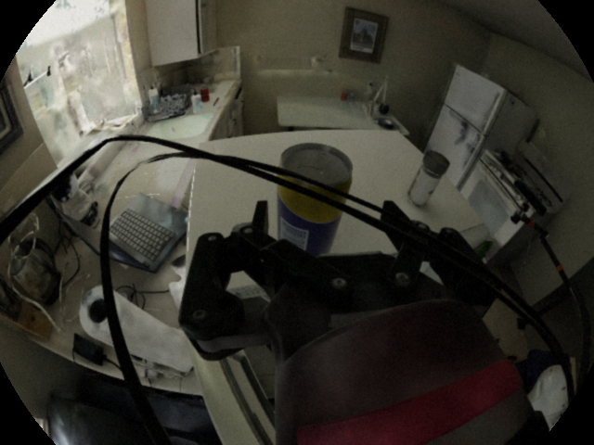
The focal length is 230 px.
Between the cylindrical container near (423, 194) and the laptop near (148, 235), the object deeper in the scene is the laptop.
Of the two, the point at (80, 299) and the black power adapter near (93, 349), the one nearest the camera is the black power adapter near (93, 349).
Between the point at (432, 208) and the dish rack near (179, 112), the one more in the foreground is the point at (432, 208).
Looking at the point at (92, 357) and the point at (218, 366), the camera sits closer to the point at (218, 366).
